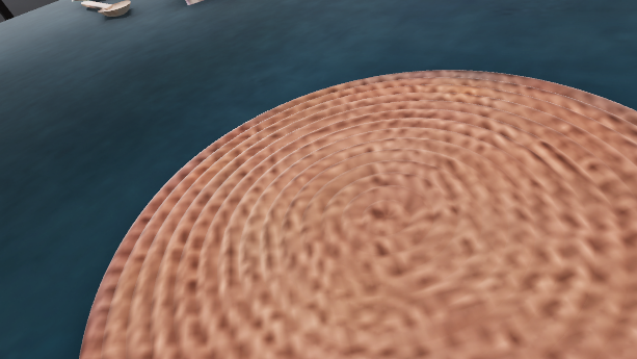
If you stretched a string from point (312, 344) straight to point (514, 255), how long would it be? Tell me briefly.
4.8 centimeters

What is the distance between the camera and point (186, 262)? Answer in a sentence.
The depth is 9.8 centimeters.

Which is the more faraway one, point (514, 255) or point (263, 81)? Answer in a sentence.
The farther one is point (263, 81).

What is the distance between the camera and point (362, 226)? Answer in a sentence.
I'd say 9.4 centimeters.

quick check: point (312, 344) or point (150, 175) closer to cam? Answer in a sentence.
That's point (312, 344).

distance point (263, 81) and point (362, 226)
Tell me briefly.
About 12.4 centimeters, straight-line.

Can you estimate how far point (150, 175) is from point (61, 198)? Answer in a sentence.
I get 3.7 centimeters.

Can you tell how far point (61, 198) is from the camera? Tell me briefly.
Approximately 15.1 centimeters.

